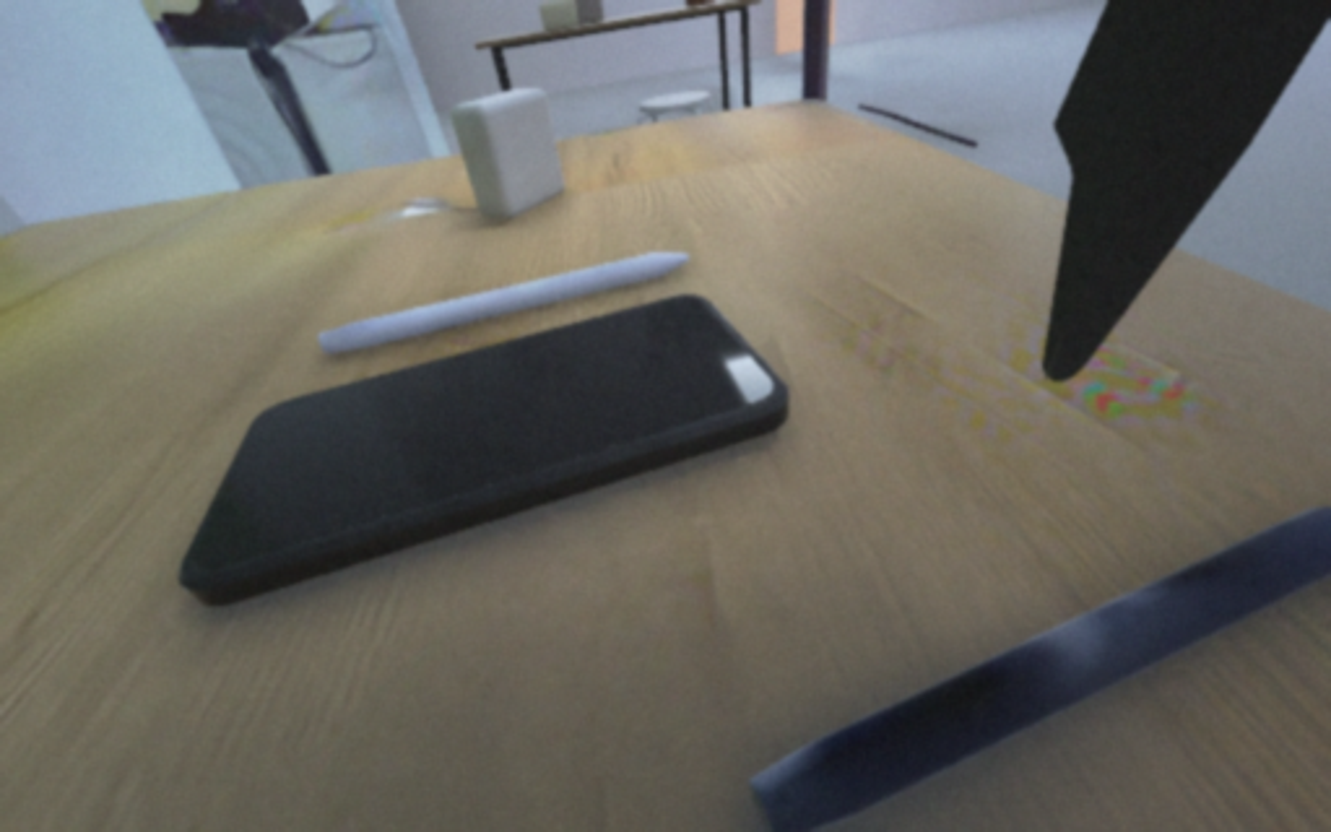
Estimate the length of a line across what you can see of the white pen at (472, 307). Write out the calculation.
Physical size ≈ 16.2 cm
Edges: (320, 344), (688, 256)
Apparent size = √((688 − 320)² + (344 − 256)²) = 378 px
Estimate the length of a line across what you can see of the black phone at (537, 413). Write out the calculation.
Physical size ≈ 15.9 cm
Edges: (203, 520), (753, 345)
Apparent size = √((753 − 203)² + (520 − 345)²) = 577 px
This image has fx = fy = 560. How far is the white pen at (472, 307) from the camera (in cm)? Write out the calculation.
Distance = focal length × physical size ÷ apparent size = 560 × 16.2 ÷ 378 = 24.0 cm
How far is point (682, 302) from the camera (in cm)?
20.7
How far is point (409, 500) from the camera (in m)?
0.142
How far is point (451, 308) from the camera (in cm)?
24.1
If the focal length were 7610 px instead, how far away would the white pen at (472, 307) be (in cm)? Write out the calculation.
Distance = focal length × physical size ÷ apparent size = 7610 × 16.2 ÷ 378 = 326.1 cm
